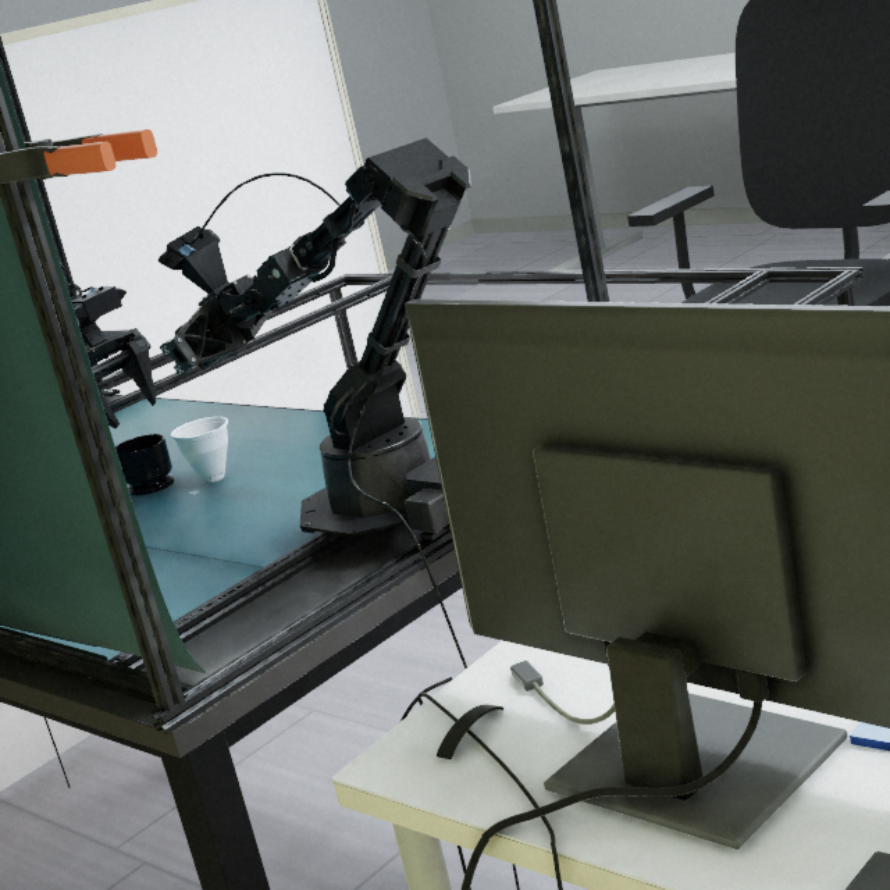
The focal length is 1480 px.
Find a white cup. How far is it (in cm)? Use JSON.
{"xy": [205, 434], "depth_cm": 201.3}
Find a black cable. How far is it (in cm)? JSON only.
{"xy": [490, 830], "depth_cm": 115.4}
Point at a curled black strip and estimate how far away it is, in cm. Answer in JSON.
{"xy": [449, 741], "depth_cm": 128.5}
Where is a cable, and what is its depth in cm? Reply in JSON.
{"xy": [527, 675], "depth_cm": 136.4}
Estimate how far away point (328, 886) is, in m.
2.373
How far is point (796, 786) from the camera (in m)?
1.125
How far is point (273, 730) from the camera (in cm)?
290.0
